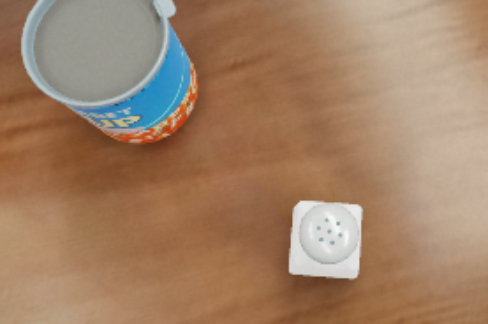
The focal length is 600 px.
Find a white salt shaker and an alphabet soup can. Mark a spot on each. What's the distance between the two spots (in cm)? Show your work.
White salt shaker: pixel (333, 254), depth ~ 26.1 cm
Alphabet soup can: pixel (178, 83), depth ~ 31.3 cm
Difference in the image plane ~ 10.9 cm
Depth difference = 31.3 - 26.1 = 5.2 cm
Straight-line distance = sqrt(difference in the image plane**2 + depth difference**2) = sqrt(10.9**2 + 5.2**2) = 12.1 cm
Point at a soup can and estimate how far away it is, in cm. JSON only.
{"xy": [101, 64], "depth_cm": 27.9}
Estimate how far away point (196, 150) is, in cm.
34.8
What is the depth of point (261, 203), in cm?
34.0
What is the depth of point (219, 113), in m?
0.354
